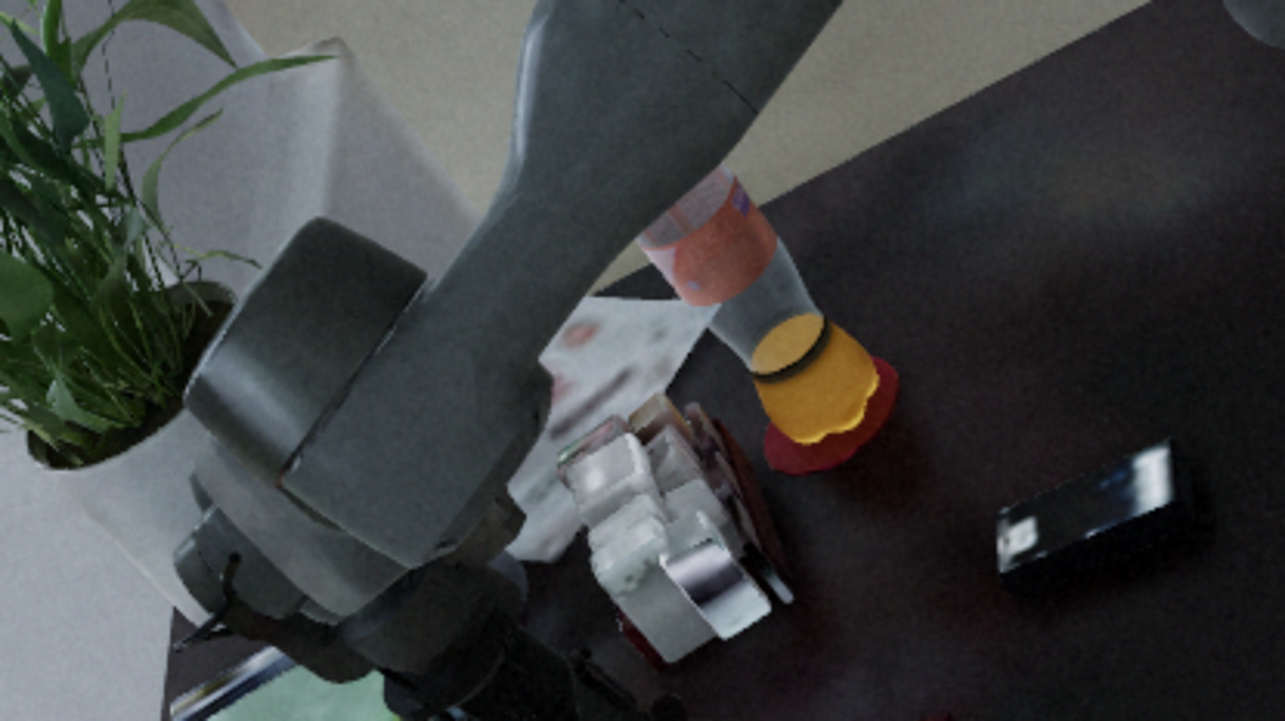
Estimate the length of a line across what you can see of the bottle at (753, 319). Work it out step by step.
Physical size: about 5.3 cm
Edge pixels: (724, 342), (801, 284)
Size in the image = sqrt((801 - 724)^2 + (342 - 284)^2) = 96 px
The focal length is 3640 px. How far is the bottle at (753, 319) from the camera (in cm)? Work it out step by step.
Distance = focal length * physical size / size in the image = 3640 * 5.3 / 96 = 201.0 cm
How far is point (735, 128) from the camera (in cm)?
128.1
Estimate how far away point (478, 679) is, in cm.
167.9
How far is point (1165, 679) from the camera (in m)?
1.80
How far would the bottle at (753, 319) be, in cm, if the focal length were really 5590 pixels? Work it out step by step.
Distance = focal length * physical size / size in the image = 5590 * 5.3 / 96 = 308.6 cm
